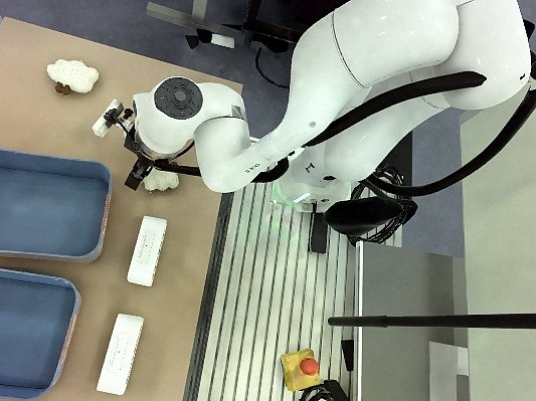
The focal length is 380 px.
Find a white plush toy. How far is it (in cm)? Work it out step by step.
Pixel: (81, 78)
Endpoints: (72, 60), (72, 90)
Size in pixels = 90 - 60 = 30 px
True size ~ 7.2 cm
Depth = focal length * true size / size in pixels = 380 * 7.2 / 30 = 91.2 cm
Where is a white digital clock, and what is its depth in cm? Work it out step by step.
Pixel: (120, 367)
Endpoints: (107, 350), (133, 357)
Size in pixels = sqrt((133 - 107)**2 + (357 - 350)**2) = 27 px
True size ~ 4.8 cm
Depth = focal length * true size / size in pixels = 380 * 4.8 / 27 = 67.6 cm
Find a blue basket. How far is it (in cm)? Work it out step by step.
Pixel: (2, 198)
Endpoints: (15, 257), (29, 152)
Size in pixels = sqrt((29 - 15)**2 + (257 - 152)**2) = 106 px
True size ~ 20.4 cm
Depth = focal length * true size / size in pixels = 380 * 20.4 / 106 = 73.1 cm
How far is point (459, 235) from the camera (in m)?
2.14
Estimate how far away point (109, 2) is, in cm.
204.3
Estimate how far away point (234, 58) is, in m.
2.13
